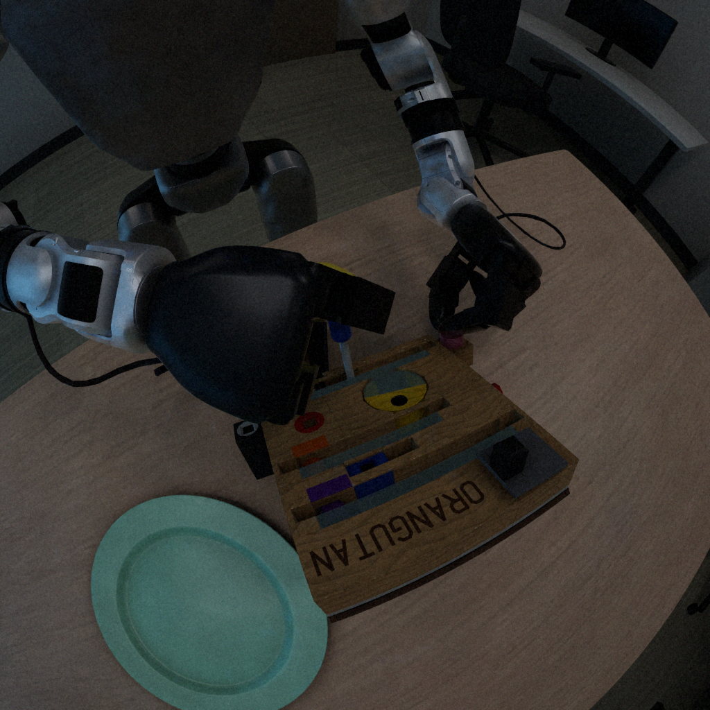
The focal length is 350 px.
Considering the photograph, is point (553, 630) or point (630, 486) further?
point (630, 486)

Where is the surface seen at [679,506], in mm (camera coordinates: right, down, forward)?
(473, 220, 327)

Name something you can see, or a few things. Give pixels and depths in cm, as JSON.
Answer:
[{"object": "wooden box", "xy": [454, 472], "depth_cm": 18.9}, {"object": "plate", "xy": [179, 604], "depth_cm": 25.4}]

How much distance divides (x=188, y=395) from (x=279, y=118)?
1862 millimetres

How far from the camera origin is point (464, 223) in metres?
0.286

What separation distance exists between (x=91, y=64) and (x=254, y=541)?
0.411m

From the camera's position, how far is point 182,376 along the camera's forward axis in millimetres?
161

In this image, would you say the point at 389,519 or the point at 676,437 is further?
the point at 676,437

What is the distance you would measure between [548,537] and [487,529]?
23.2 centimetres

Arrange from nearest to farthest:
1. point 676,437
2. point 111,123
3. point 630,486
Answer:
point 111,123 → point 630,486 → point 676,437

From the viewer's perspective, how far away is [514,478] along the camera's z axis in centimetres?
16.8

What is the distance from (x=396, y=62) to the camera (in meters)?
0.277

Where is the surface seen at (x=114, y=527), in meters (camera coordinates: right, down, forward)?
(-0.241, 0.172, 0.268)

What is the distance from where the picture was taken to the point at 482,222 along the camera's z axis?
10.49 inches

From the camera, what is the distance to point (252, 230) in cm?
127.7

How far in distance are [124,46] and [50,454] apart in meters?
0.415

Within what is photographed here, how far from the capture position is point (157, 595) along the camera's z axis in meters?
0.254

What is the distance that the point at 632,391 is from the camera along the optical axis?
15.35 inches
